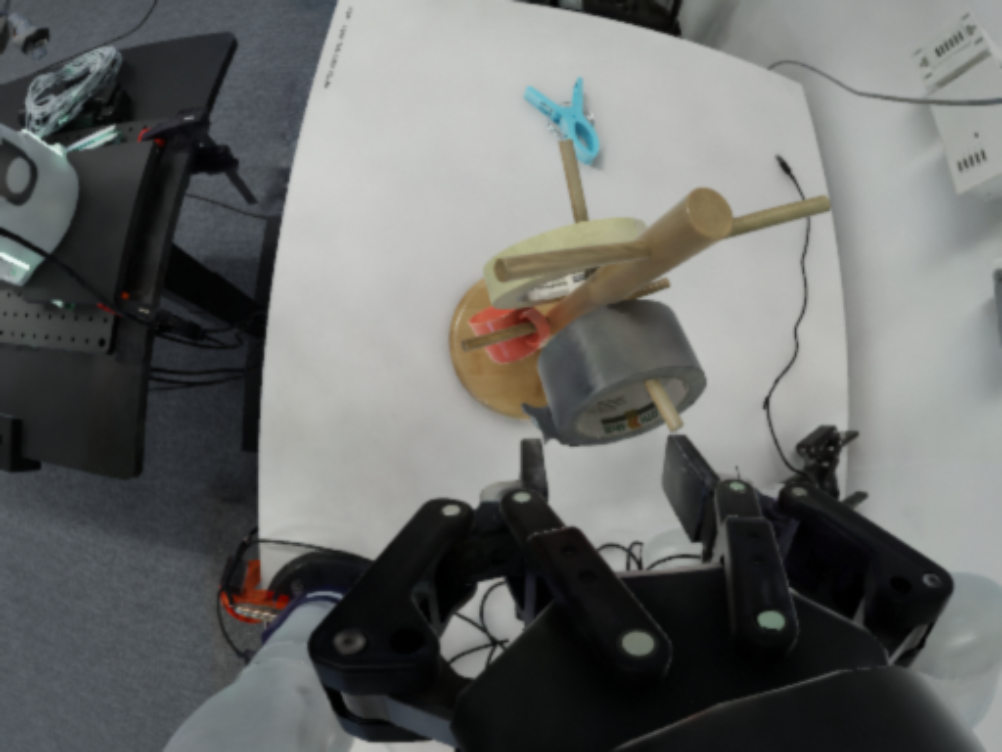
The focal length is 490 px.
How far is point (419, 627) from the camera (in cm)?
7.8
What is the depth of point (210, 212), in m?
1.162
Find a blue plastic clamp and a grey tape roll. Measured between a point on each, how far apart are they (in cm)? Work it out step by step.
Blue plastic clamp: at (570, 118), depth: about 52.0 cm
Grey tape roll: at (654, 345), depth: about 26.5 cm
Offset across the image: about 28.9 cm
Depth offset = 52.0 - 26.5 = 25.5 cm
Straight-line distance = sqrt(offset across the image^2 + depth offset^2) = sqrt(28.9^2 + 25.5^2) = 38.5 cm
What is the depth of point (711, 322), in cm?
55.0
